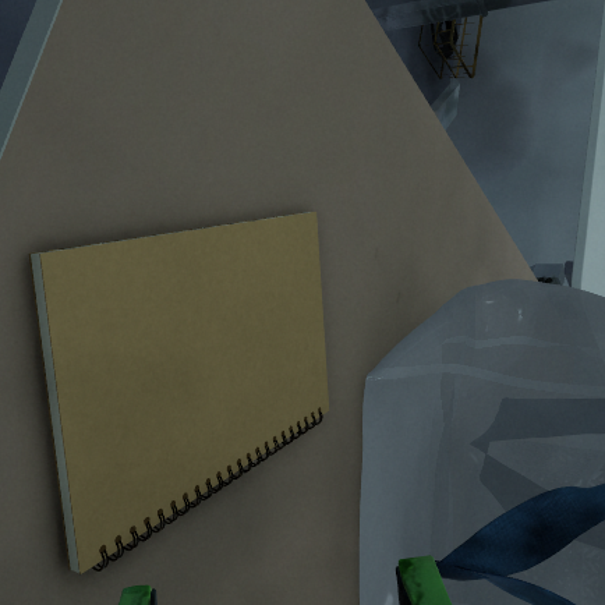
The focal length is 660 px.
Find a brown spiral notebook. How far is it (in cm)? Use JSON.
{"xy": [211, 353], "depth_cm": 34.6}
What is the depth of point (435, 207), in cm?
63.5
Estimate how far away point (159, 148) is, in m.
0.323
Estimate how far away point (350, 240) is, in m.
0.492
